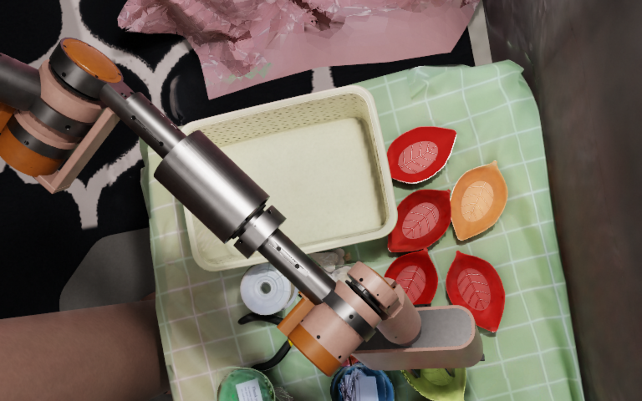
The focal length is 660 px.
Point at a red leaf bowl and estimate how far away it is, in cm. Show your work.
Location: (426, 159)
Edges: (421, 126), (421, 181)
Size in pixels = 181 - 126 = 55 px
Physical size ~ 7.6 cm
Depth = focal length * physical size / size in pixels = 660 * 7.6 / 55 = 91.2 cm
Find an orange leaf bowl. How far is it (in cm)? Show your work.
Location: (474, 188)
Edges: (451, 211), (507, 188)
Size in pixels = sqrt((507 - 451)**2 + (211 - 188)**2) = 61 px
Physical size ~ 8.0 cm
Depth = focal length * physical size / size in pixels = 660 * 8.0 / 61 = 86.6 cm
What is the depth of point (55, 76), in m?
0.577
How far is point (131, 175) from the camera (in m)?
1.406
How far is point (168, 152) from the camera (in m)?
0.581
